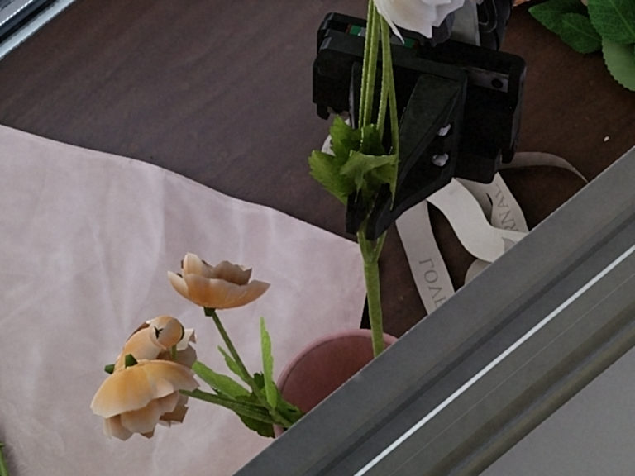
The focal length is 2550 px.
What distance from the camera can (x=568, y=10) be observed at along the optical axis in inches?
66.85

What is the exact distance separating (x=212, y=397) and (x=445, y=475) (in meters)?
0.679

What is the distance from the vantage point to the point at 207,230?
5.564ft

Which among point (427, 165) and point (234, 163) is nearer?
point (427, 165)

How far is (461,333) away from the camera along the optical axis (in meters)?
0.589

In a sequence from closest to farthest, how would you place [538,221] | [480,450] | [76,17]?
[480,450] < [538,221] < [76,17]

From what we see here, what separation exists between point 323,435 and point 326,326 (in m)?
1.069

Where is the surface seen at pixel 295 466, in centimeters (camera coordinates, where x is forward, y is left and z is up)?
(58.3, 0.5, -5.2)

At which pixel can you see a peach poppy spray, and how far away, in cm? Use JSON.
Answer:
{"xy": [157, 393], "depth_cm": 115.6}

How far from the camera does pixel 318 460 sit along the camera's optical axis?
584mm

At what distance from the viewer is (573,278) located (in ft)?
1.966

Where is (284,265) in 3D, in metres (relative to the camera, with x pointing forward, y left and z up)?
(1.674, 0.021, -0.018)

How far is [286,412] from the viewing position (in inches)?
52.22

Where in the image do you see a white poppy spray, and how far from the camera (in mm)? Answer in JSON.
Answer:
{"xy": [351, 155], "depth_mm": 1129}

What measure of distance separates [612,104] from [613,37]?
0.156 ft

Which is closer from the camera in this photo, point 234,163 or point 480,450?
point 480,450

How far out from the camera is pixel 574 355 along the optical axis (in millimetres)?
585

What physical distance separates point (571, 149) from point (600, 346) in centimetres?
109.0

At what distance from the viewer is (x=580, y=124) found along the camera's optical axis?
1.695 metres
